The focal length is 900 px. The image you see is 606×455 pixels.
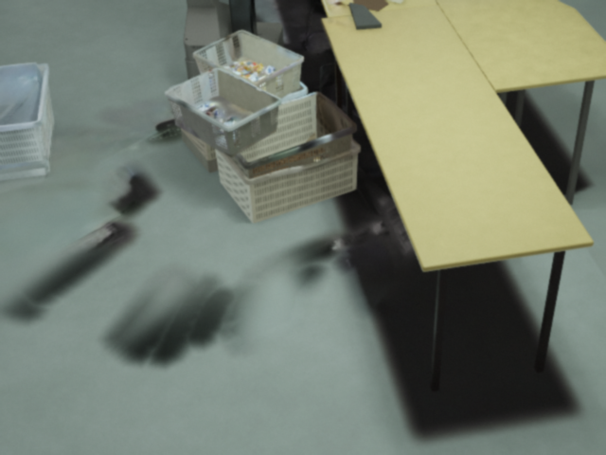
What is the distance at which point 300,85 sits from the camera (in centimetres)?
465.2

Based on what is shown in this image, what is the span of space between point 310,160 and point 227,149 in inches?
15.80

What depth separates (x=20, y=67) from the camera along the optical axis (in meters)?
4.82

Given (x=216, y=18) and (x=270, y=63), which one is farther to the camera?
(x=216, y=18)

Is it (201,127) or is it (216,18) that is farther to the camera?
(216,18)

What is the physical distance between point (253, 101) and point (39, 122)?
1066 millimetres

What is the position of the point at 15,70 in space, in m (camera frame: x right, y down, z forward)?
(-1.529, -0.834, 4.813)

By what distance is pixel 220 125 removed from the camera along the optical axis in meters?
4.07

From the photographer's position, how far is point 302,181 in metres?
4.28

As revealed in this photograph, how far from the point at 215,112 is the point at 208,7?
3.104 feet

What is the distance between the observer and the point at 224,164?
4395 millimetres

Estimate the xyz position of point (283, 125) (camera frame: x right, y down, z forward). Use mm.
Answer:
(-98, -515, 4573)

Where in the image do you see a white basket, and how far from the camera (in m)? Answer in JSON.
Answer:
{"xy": [250, 98], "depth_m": 4.365}

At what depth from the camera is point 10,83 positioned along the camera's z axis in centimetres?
476.7

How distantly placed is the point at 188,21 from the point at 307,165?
1361 millimetres

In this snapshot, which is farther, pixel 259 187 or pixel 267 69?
pixel 267 69

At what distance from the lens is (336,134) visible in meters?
4.26

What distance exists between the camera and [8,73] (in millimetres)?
4802
